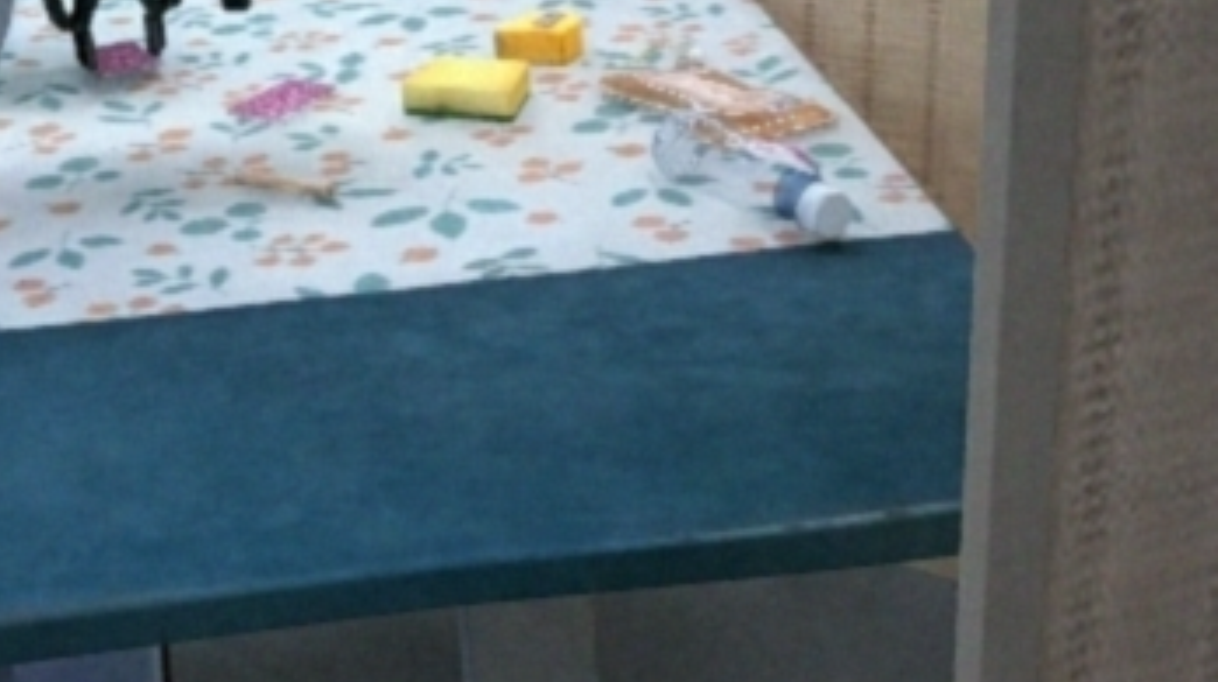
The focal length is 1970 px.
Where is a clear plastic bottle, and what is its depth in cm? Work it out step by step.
Position in the image: (757, 183)
Endpoints: (722, 202), (748, 135)
Apparent span = √((748 - 722)² + (202 - 135)²) = 72 px
Actual span ≈ 5.0 cm
Depth = focal length × actual span / apparent span = 1970 × 5.0 / 72 = 136.8 cm
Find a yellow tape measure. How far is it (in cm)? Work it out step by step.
Position in the image: (547, 36)
Endpoints: (494, 38), (584, 38)
Apparent span = 584 - 494 = 90 px
Actual span ≈ 7.7 cm
Depth = focal length × actual span / apparent span = 1970 × 7.7 / 90 = 168.5 cm
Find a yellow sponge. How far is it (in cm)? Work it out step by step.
Position in the image: (456, 99)
Endpoints: (403, 84), (528, 92)
Apparent span = √((528 - 403)² + (92 - 84)²) = 125 px
Actual span ≈ 10.2 cm
Depth = focal length × actual span / apparent span = 1970 × 10.2 / 125 = 160.8 cm
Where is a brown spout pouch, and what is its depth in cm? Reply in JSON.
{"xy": [754, 103], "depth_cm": 152.1}
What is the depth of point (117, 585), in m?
1.017
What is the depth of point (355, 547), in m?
1.029
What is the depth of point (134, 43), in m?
1.850
